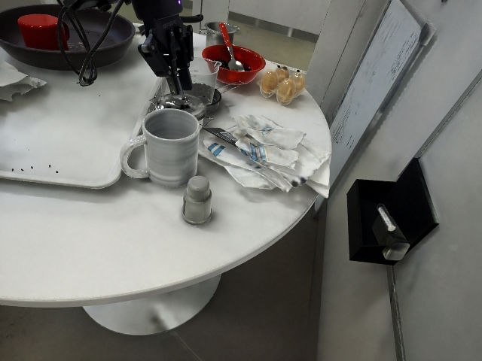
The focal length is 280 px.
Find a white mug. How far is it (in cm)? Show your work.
Location: (162, 142)
Endpoints: (123, 144), (197, 149)
Apparent span = √((197 − 123)² + (149 − 144)²) = 74 px
Actual span ≈ 10.5 cm
Depth = focal length × actual span / apparent span = 280 × 10.5 / 74 = 39.7 cm
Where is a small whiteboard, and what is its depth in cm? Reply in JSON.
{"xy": [365, 89], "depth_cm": 120.0}
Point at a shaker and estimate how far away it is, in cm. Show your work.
Location: (200, 213)
Endpoints: (183, 205), (211, 207)
Apparent span = √((211 − 183)² + (207 − 205)²) = 28 px
Actual span ≈ 4.0 cm
Depth = focal length × actual span / apparent span = 280 × 4.0 / 28 = 40.0 cm
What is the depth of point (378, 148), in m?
0.954
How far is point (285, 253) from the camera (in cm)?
126.7
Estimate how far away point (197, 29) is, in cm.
186.8
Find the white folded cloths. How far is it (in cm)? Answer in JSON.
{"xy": [271, 147], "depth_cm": 46.7}
